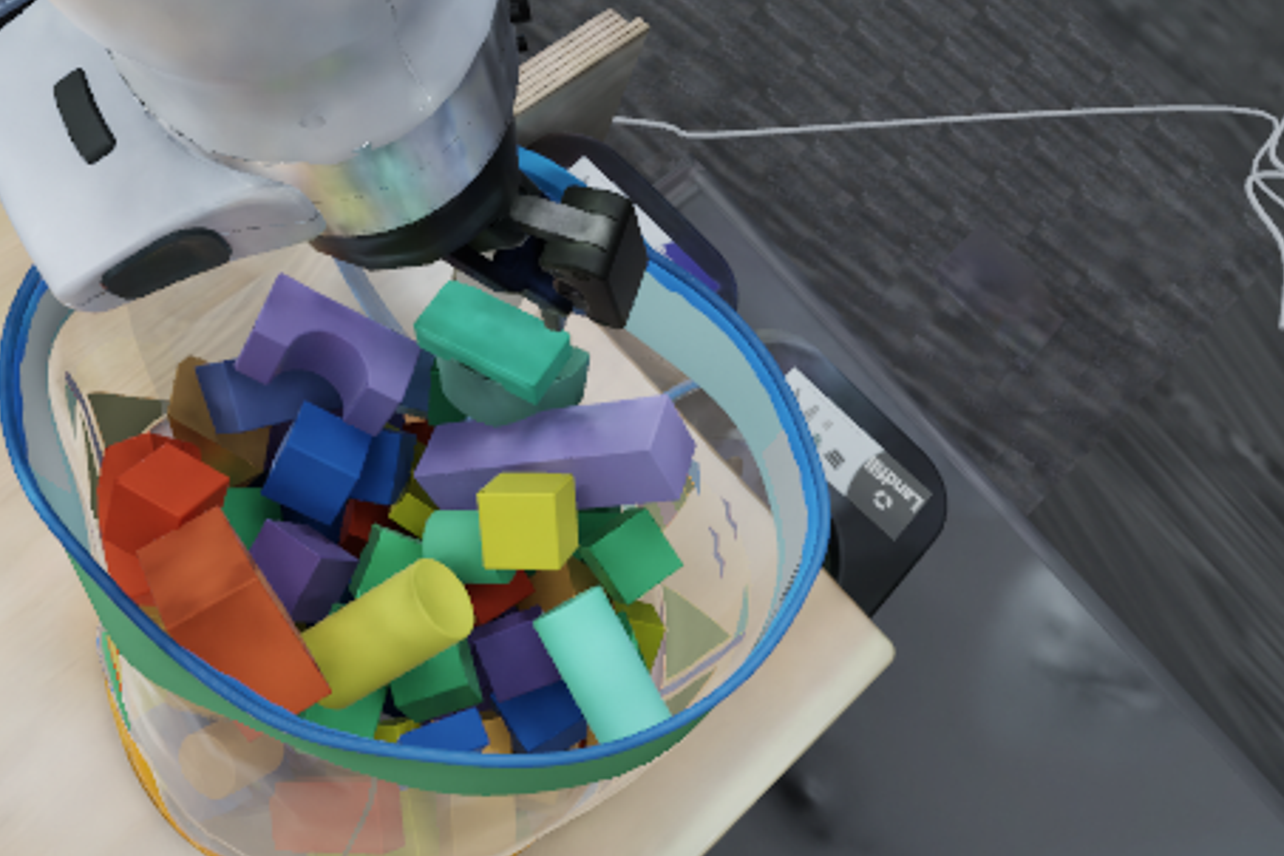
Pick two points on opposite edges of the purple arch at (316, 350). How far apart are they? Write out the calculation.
Real size ≈ 7.3 cm
Edges: (256, 320), (404, 394)
Size in pixels = sqrt((404 - 256)^2 + (394 - 320)^2) = 165 px
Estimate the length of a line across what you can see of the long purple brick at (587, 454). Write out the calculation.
Real size ≈ 14.0 cm
Edges: (413, 471), (696, 444)
Size in pixels = sqrt((696 - 413)^2 + (471 - 444)^2) = 284 px
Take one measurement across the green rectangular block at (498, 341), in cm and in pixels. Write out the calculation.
Real size ≈ 6.9 cm
Edges: (426, 306), (558, 371)
Size in pixels = sqrt((558 - 426)^2 + (371 - 306)^2) = 147 px
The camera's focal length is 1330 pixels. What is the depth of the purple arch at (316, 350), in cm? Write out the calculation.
Depth = focal length * real size / size in pixels = 1330 * 7.3 / 165 = 58.8 cm
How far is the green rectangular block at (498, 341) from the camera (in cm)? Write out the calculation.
Depth = focal length * real size / size in pixels = 1330 * 6.9 / 147 = 62.4 cm
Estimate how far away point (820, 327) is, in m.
2.042
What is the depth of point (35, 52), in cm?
30.7
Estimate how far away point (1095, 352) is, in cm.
216.5
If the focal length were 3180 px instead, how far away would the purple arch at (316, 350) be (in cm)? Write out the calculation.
Depth = focal length * real size / size in pixels = 3180 * 7.3 / 165 = 140.7 cm
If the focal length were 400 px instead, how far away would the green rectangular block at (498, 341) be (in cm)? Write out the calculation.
Depth = focal length * real size / size in pixels = 400 * 6.9 / 147 = 18.8 cm
